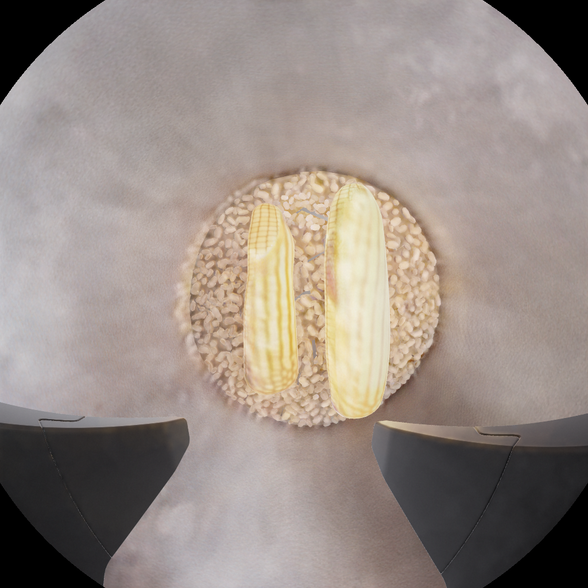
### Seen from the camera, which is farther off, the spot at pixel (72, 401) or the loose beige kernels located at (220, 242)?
the loose beige kernels located at (220, 242)

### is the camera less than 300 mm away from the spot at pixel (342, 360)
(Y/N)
Y

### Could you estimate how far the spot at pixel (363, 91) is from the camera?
92 mm

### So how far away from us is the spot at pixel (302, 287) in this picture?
218 mm

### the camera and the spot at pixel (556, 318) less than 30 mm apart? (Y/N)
N

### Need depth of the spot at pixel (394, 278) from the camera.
207 mm

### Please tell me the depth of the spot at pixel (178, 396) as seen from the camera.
176 mm

